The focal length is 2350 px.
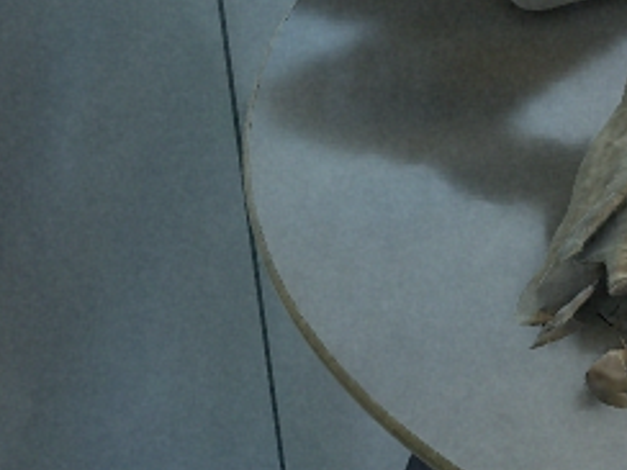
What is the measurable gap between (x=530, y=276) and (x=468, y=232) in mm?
53

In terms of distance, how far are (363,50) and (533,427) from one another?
0.368 meters

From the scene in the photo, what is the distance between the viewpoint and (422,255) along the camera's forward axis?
1.268 m

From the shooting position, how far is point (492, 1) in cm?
147.3

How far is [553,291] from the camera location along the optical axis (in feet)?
3.964

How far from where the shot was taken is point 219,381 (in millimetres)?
2107

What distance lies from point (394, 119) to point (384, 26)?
0.105 m

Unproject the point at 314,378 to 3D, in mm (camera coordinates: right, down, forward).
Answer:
(1, 144, 2369)

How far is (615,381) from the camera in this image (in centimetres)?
115.3

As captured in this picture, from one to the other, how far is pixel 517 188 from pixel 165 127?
65.0 centimetres

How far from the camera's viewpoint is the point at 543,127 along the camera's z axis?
1.355 metres

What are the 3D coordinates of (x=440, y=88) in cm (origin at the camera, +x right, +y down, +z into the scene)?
(7.6, -8.7, 139.8)

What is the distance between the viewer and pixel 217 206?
2.046 meters

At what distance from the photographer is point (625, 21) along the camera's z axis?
1.438 m

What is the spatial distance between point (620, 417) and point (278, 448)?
116.8 cm

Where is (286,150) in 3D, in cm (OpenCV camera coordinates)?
(-1.6, -4.9, 136.1)

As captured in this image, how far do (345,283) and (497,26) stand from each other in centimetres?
26.6

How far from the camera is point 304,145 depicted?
1.364m
